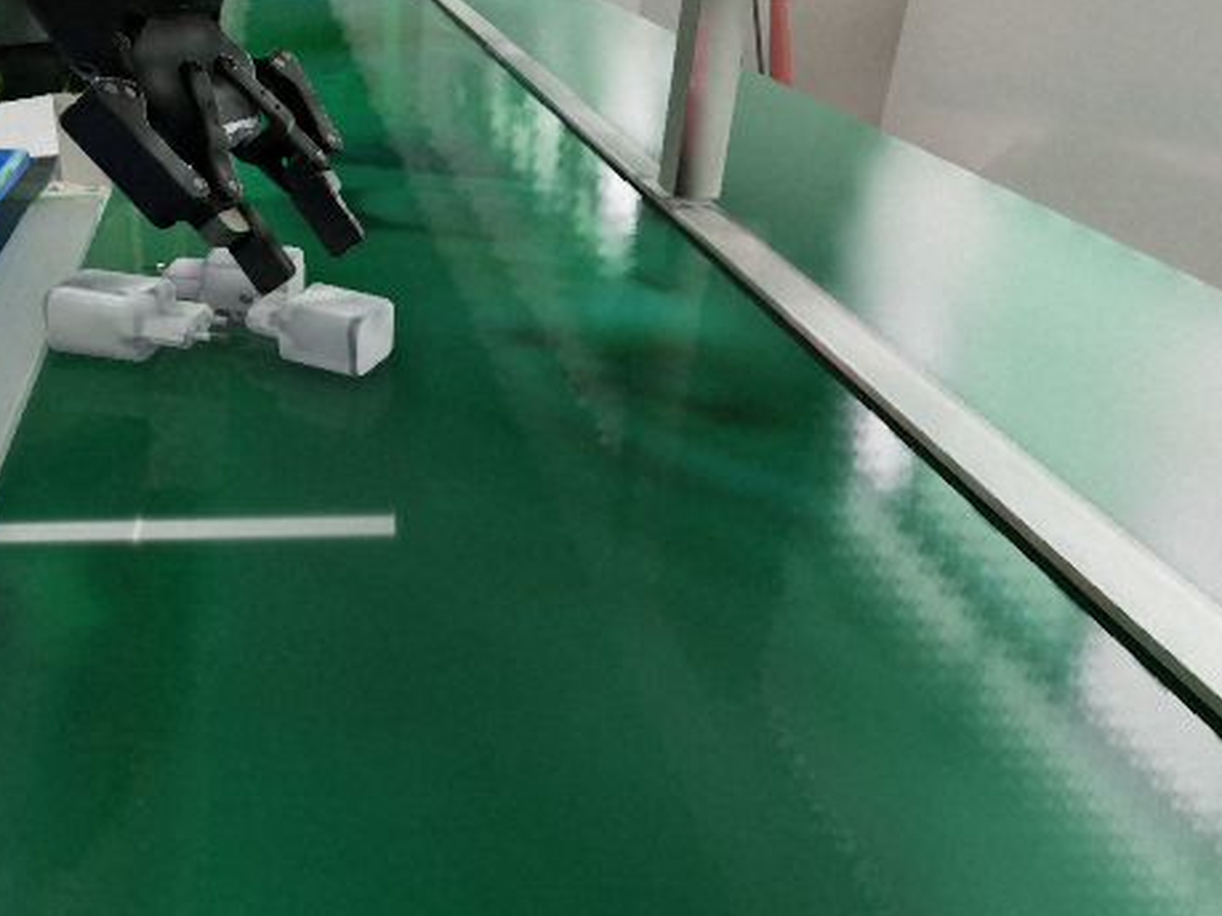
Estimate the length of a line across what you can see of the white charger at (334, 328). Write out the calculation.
Real size ≈ 6.8 cm
Endpoints: (250, 307), (391, 343)
Apparent size = √((391 - 250)² + (343 - 307)²) = 146 px
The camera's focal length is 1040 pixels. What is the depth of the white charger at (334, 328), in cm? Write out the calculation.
Distance from the camera = focal length × real size / apparent size = 1040 × 6.8 / 146 = 48.4 cm
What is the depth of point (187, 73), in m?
0.454
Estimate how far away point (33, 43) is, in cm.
49.8
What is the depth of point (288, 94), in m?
0.525
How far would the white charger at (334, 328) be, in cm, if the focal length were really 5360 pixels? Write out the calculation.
Distance from the camera = focal length × real size / apparent size = 5360 × 6.8 / 146 = 249.6 cm
